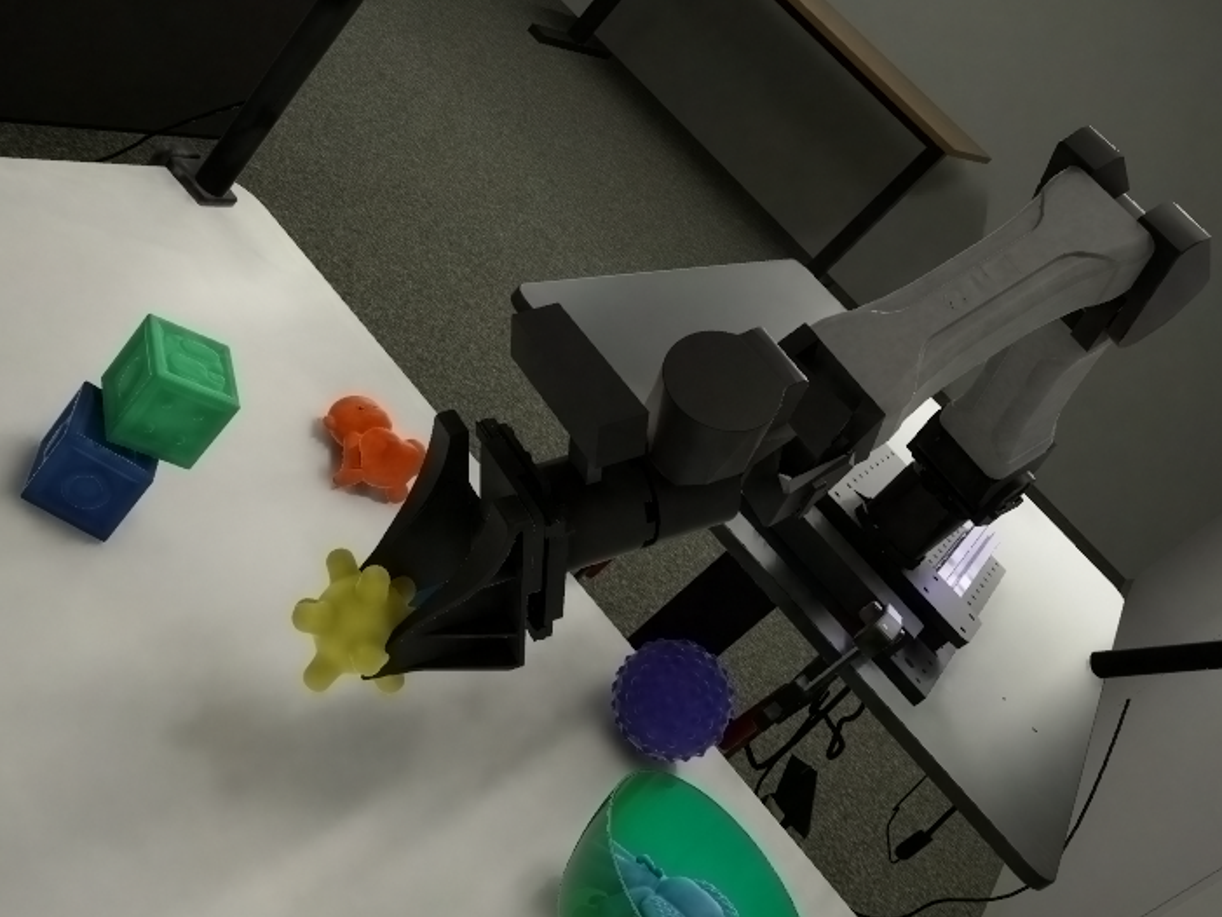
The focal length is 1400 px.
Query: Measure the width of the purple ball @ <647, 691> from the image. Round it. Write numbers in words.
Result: eight centimetres
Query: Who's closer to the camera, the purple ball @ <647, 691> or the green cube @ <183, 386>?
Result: the green cube
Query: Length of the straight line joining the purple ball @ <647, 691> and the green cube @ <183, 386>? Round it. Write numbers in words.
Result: forty centimetres
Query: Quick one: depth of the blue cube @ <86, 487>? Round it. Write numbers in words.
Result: seventy-seven centimetres
